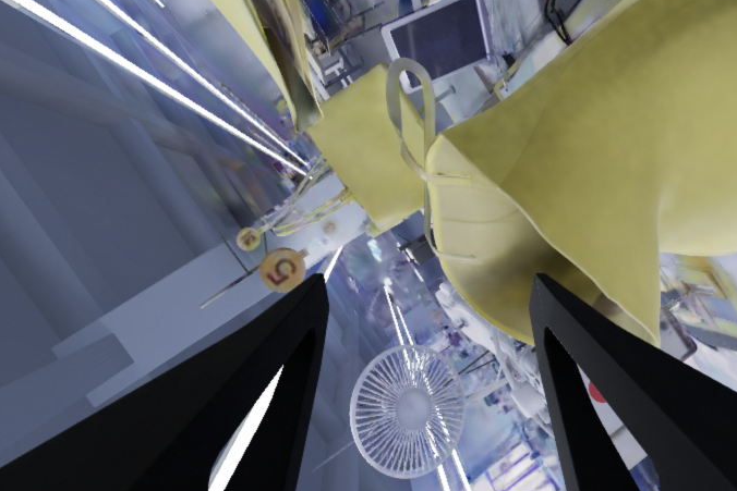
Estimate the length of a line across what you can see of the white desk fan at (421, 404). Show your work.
Real size ≈ 20.3 cm
Endpoints: (369, 363), (460, 435)
Size in the image = √((460 - 369)² + (435 - 363)²) = 116 px
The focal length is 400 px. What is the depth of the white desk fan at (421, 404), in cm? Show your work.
Depth = focal length · real size / size in the image = 400 · 20.3 / 116 = 70.0 cm
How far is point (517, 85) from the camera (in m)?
0.678
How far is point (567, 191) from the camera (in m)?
0.219
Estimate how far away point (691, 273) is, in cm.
53.6
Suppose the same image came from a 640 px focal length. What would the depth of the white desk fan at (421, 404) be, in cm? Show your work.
Depth = focal length · real size / size in the image = 640 · 20.3 / 116 = 112.0 cm
